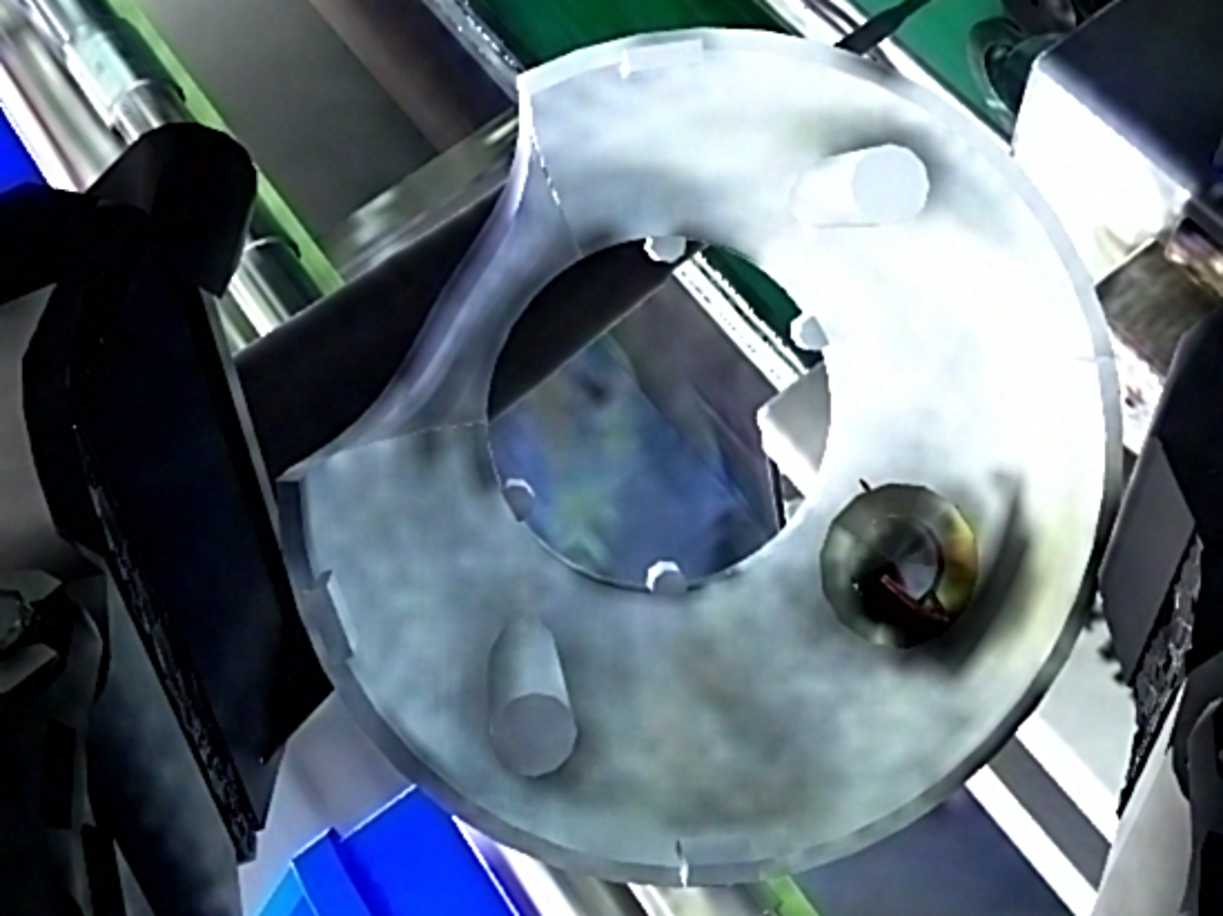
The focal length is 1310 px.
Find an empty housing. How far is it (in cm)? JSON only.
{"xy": [602, 758], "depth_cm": 13.1}
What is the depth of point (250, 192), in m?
0.10
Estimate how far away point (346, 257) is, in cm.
83.2
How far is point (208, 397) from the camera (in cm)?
10.3
